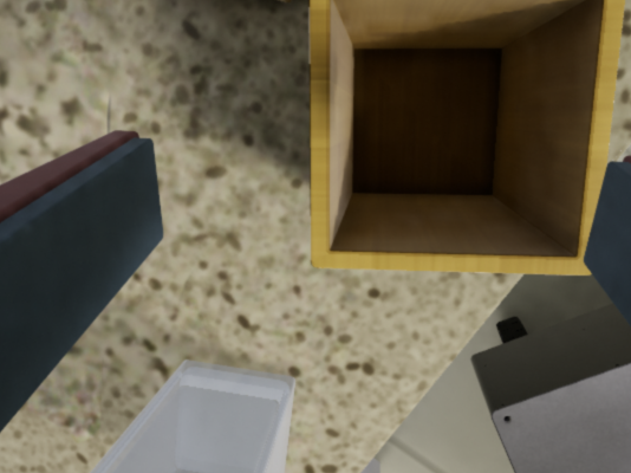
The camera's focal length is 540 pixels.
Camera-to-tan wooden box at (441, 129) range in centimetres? about 28.1 cm
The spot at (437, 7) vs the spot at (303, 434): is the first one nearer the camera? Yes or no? yes
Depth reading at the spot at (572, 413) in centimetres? about 77.8 cm
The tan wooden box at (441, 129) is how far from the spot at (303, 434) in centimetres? about 20.2 cm
